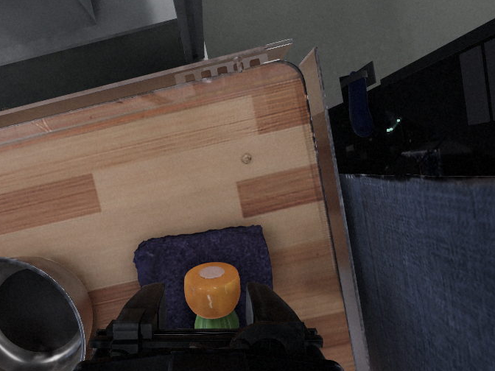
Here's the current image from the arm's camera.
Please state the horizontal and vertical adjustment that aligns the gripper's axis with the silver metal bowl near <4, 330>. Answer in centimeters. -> Move 16.5 centimeters to the left and 5.4 centimeters down.
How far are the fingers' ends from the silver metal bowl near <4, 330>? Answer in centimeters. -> 18.5 centimeters away.
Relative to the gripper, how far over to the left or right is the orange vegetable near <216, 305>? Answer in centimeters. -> Estimate: 0.6 centimeters to the right.
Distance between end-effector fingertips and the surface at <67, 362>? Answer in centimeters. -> Estimated at 14.5 centimeters.
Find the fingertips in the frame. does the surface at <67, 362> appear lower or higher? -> The surface at <67, 362> is lower in the frame.
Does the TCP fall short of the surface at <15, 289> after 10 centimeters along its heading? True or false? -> False.
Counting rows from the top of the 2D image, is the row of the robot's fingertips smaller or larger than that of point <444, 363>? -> The row number is smaller for the robot's fingertips.
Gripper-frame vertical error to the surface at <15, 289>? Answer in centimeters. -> The up/down move of the end effector in its own frame that lines it up with the surface at <15, 289> is 2.0 centimeters down.
